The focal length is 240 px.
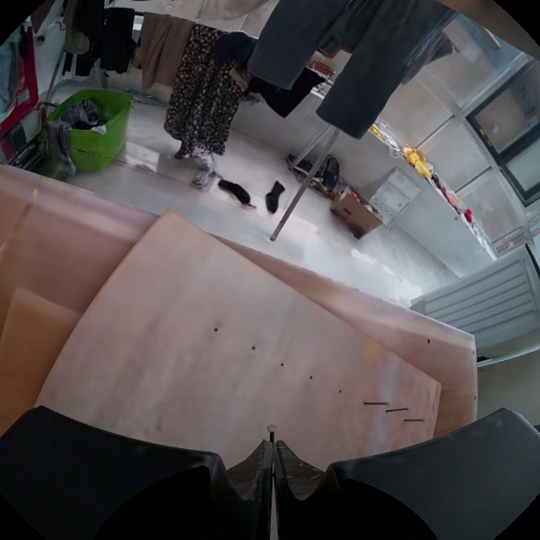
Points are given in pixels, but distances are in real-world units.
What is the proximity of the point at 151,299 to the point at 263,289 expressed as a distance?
8.6 cm

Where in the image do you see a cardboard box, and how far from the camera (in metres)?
(359, 217), 1.413 metres

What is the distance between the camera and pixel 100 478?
0.34 inches

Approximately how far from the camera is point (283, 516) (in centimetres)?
3.7

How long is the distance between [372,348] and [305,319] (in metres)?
0.084

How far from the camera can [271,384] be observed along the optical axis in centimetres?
16.2

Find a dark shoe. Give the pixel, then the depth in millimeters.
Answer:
(329, 177), 1467 millimeters

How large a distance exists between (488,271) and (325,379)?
4.551 ft

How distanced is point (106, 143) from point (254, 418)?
118.0cm

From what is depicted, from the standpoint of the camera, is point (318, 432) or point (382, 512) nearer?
point (382, 512)

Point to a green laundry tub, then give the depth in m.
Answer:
[87,147], 0.738 m

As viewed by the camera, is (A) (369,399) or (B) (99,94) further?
(B) (99,94)

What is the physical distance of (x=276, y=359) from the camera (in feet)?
0.564

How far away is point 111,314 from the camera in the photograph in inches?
5.25

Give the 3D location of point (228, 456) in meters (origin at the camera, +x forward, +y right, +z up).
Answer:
(0.127, -0.028, -0.126)

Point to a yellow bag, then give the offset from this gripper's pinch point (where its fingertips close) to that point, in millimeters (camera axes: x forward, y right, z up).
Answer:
[417, 162], offset (1264, 1035, 839)

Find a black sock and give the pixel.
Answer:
(271, 205)

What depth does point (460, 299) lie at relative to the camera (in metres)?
1.083

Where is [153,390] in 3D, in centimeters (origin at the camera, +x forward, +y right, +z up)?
(12.7, -7.4, -7.6)

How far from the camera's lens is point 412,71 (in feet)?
2.262

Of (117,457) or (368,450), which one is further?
(368,450)

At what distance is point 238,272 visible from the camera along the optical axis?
18.8cm
